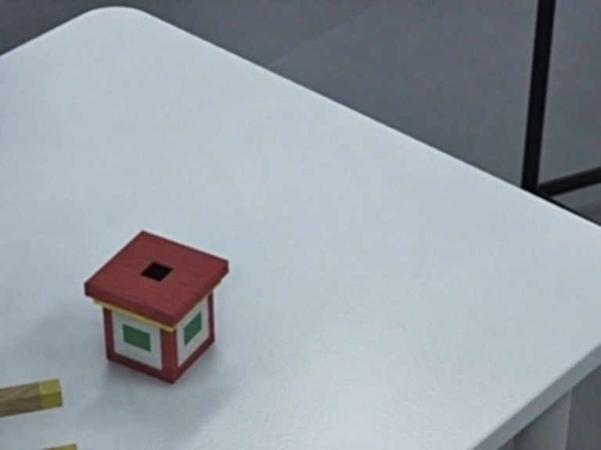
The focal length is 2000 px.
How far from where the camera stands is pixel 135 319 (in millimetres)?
1321

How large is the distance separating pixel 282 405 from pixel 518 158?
1714 mm

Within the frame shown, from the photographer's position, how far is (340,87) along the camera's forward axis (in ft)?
10.321

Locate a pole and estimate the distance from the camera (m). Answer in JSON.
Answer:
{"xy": [43, 401], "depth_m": 1.223}

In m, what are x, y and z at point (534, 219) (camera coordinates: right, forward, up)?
(0.175, 1.492, 0.004)

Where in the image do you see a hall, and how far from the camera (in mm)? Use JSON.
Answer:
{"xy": [156, 295], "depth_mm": 1306}

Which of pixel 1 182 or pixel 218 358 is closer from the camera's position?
pixel 218 358

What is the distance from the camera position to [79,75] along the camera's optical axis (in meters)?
1.661

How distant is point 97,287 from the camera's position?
1.313 meters

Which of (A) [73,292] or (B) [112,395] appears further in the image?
(A) [73,292]

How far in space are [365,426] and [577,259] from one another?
0.789 ft

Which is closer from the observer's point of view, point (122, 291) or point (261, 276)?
point (122, 291)

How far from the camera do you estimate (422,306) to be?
140.7cm

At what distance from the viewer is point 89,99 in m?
1.630

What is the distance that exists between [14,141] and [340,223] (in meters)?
0.279

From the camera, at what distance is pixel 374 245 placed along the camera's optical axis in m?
1.466

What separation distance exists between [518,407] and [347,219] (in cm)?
23.9

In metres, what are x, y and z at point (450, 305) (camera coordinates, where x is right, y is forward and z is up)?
(0.105, 1.408, -0.057)

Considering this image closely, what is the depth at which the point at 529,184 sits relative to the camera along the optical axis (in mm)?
2799
